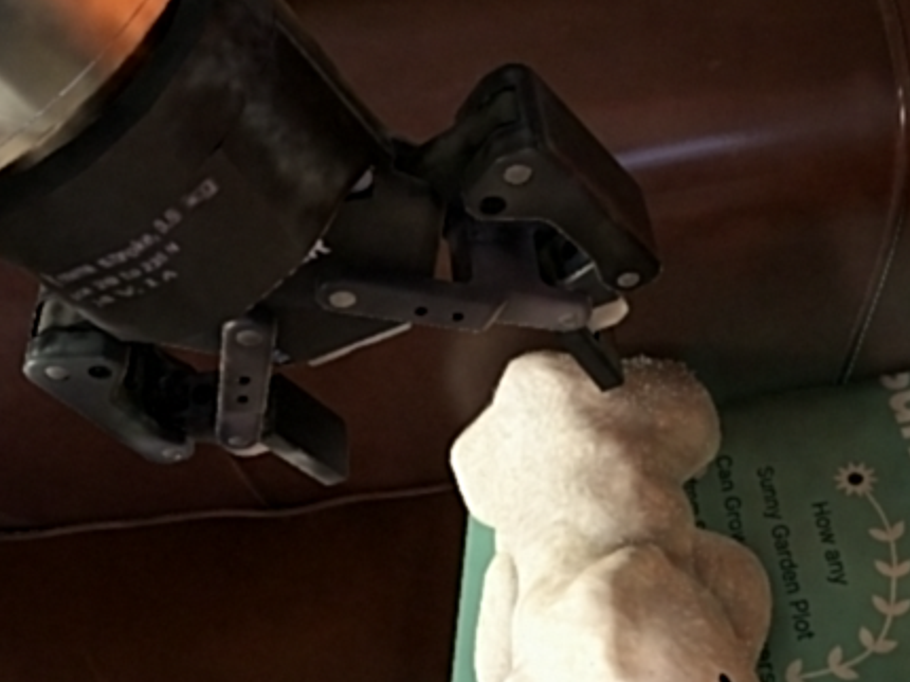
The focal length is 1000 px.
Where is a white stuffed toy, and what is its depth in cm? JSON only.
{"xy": [661, 670], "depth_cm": 28.1}
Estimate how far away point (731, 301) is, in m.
0.37
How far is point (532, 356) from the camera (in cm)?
38.0
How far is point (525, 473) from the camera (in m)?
0.36
